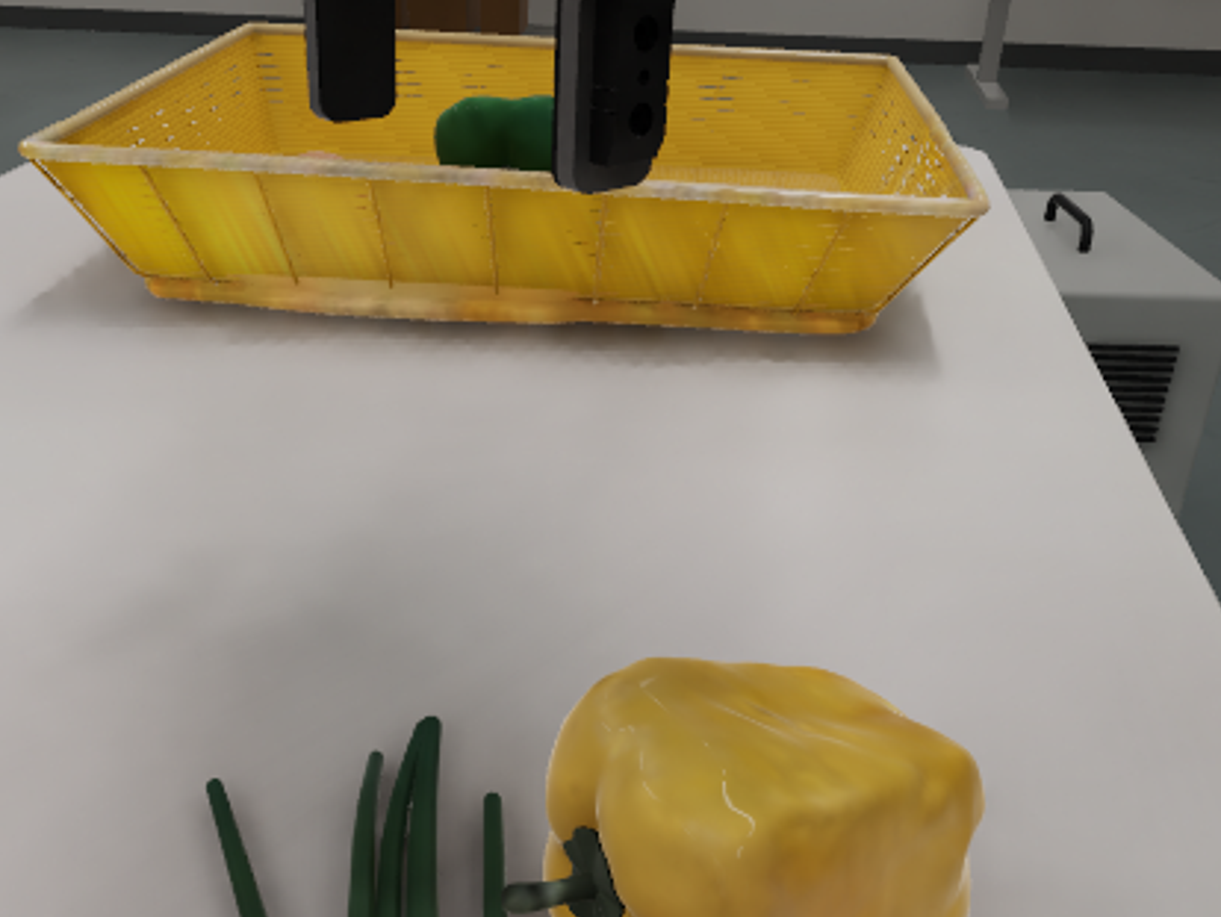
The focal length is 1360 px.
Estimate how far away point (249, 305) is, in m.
0.629
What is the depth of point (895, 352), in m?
0.584
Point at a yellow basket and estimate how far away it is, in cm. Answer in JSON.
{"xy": [741, 231], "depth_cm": 55.8}
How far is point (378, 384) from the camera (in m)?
0.551
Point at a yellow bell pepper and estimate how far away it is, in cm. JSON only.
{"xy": [744, 800], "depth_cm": 22.5}
